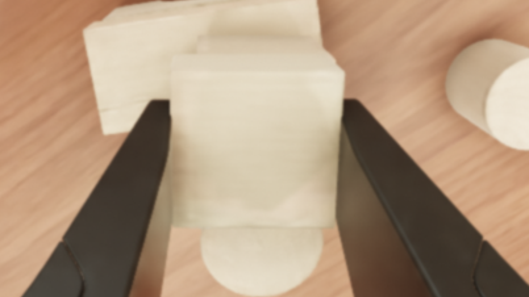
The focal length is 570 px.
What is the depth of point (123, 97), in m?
0.152
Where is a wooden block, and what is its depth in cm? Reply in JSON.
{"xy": [273, 116], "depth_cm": 9.7}
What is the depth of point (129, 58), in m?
0.149
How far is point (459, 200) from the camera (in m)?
0.207
